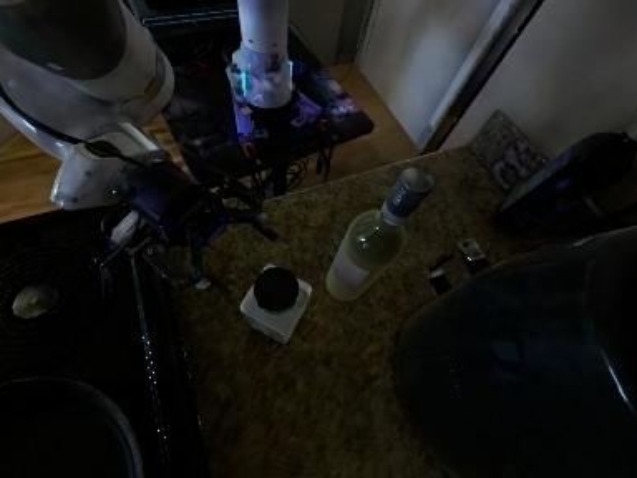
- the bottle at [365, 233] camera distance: 12.1 inches
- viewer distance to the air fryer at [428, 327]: 14.3 inches
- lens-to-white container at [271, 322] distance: 13.2 inches
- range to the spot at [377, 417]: 16.4 inches
